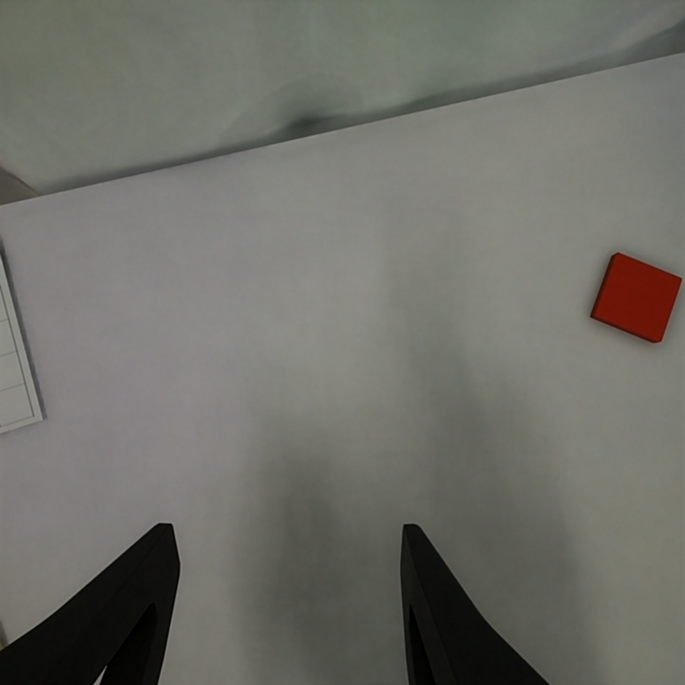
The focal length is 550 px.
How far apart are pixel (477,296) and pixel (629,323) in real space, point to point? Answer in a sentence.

distance from pixel (477,296) to pixel (629,323) is roughly 5.5 cm

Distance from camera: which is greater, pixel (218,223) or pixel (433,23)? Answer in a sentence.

In this photo, of pixel (218,223) and pixel (433,23), the more distant one is pixel (218,223).

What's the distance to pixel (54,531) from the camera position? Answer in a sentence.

The distance from the camera to pixel (54,531) is 18.8 cm.

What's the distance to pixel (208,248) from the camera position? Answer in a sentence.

From the viewpoint of this photo, pixel (208,248) is 20.1 cm away.

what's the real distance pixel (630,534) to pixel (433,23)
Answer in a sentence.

The distance of pixel (630,534) from pixel (433,23) is about 18.6 cm.

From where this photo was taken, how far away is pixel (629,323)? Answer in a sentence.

Pixel (629,323) appears at a camera distance of 19.8 cm.

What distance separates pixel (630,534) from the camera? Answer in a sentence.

Pixel (630,534) appears at a camera distance of 19.3 cm.

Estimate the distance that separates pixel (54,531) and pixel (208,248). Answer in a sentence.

The segment joining pixel (54,531) and pixel (208,248) has a length of 11.2 cm.

